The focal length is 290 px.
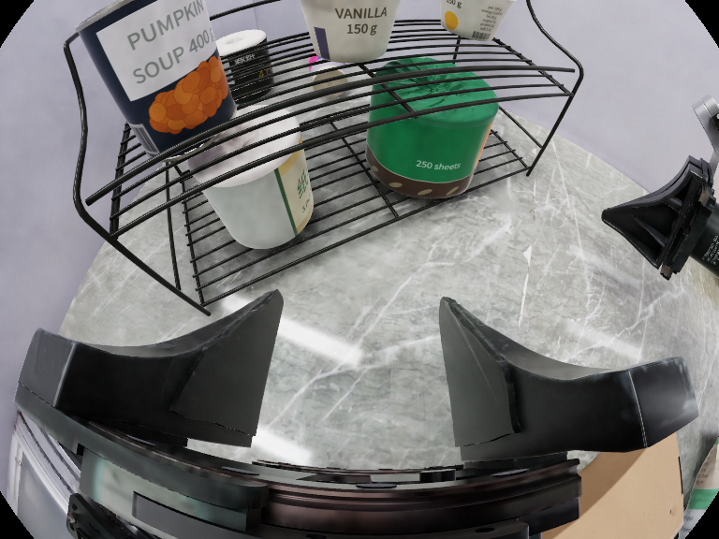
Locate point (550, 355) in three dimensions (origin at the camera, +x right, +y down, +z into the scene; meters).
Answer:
(0.193, 0.086, 0.241)

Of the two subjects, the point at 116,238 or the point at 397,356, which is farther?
the point at 397,356

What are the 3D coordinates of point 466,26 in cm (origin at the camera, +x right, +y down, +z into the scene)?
(11.7, -26.6, 22.5)

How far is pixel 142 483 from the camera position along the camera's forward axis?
0.074ft

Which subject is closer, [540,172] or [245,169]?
[245,169]

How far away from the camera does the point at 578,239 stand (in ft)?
0.98

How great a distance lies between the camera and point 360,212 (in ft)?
1.00

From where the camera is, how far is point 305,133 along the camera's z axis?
35.9 centimetres

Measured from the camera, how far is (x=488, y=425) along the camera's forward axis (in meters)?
0.08

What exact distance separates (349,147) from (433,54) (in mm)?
150

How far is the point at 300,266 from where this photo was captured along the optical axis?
27.8 cm

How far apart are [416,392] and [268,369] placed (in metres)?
0.15

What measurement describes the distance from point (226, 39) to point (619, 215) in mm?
573

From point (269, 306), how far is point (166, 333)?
0.20 m

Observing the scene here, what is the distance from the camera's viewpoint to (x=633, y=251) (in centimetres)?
29.6

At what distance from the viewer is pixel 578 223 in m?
0.31

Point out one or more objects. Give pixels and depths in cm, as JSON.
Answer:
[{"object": "black wire rack", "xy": [122, 177], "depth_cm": 11.7}]
